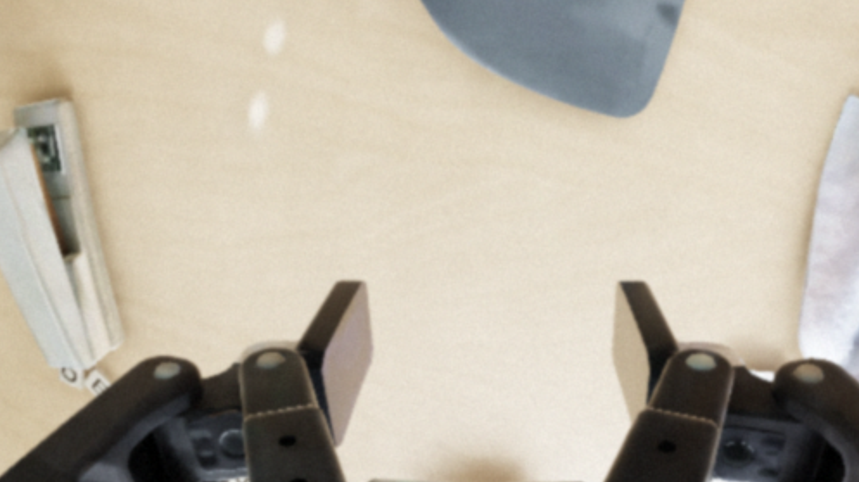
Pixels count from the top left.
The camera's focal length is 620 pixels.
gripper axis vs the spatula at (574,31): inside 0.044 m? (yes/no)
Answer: no
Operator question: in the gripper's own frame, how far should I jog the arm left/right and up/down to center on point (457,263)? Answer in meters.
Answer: The gripper should go 0.020 m left and 0.039 m down.
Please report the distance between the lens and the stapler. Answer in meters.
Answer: The depth is 0.230 m.
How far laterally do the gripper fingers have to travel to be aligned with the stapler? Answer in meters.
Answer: My estimate is 0.215 m left.
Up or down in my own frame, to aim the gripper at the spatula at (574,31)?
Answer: It's up in the gripper's frame.
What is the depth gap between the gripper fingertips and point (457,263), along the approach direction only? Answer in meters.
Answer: Something like 0.129 m.
